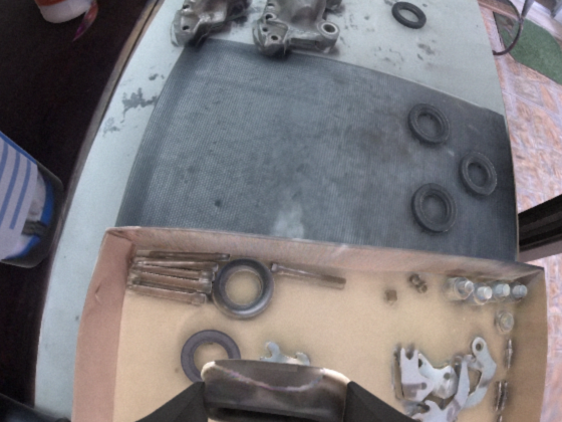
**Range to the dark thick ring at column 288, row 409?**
8.6 centimetres

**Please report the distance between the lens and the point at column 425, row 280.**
26.6 centimetres

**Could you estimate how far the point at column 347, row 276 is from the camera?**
26.2 centimetres

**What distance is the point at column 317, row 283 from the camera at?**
25.8 centimetres

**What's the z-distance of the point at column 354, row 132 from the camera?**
30.2 centimetres

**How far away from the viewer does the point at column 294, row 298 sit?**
25.4 centimetres

